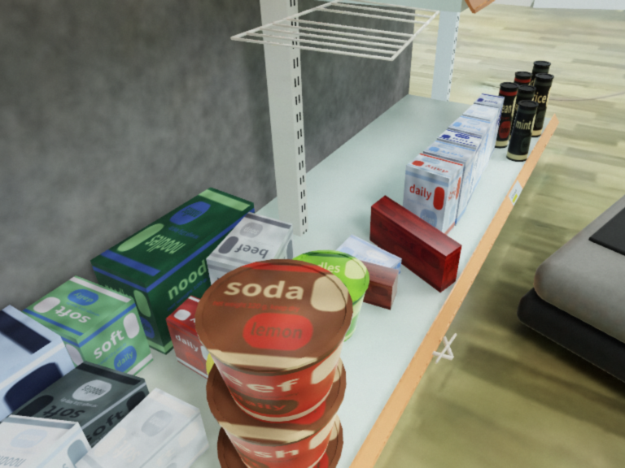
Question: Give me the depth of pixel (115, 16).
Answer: 0.711 m

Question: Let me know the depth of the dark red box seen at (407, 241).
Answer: 0.943 m

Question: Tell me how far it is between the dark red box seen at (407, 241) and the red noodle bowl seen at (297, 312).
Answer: 0.529 m

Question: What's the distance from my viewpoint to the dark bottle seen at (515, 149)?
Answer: 1.304 m

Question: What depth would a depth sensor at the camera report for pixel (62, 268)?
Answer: 0.754 m

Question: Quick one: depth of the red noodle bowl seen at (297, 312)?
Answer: 0.453 m

